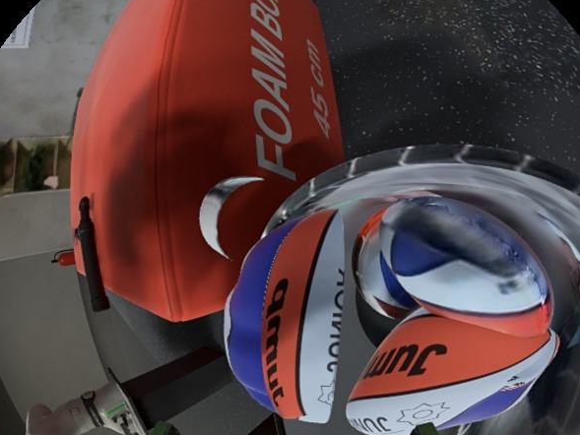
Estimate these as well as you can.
Depth aside, aligning with the spot at (417, 176) needs a move of 9.3 cm to the right and 11.2 cm up.
Depth aside, aligning with the spot at (475, 178) needs a move of 12.9 cm to the right and 11.2 cm up.
The lateral offset of the black hand pump near (94, 278) from the gripper fingertips is 34.5 cm to the left.
The along-axis distance from the fingertips to the spot at (444, 334) works out to 7.3 cm.
Counting only the direction the gripper points, the black hand pump near (94, 278) is ahead of the jaw tips by 24.5 cm.
